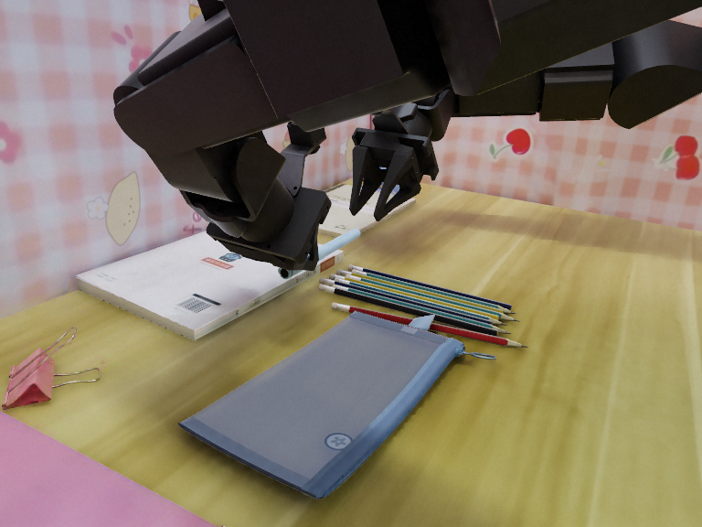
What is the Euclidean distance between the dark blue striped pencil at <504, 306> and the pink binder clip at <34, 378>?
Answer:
roughly 41.9 cm
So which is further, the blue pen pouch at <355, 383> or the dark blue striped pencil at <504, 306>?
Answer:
the dark blue striped pencil
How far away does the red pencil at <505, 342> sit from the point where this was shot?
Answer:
roughly 48.0 cm
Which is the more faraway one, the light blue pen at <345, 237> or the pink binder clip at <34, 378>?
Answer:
the light blue pen
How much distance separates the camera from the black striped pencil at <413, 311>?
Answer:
roughly 52.6 cm
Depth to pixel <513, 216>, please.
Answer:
roughly 83.4 cm
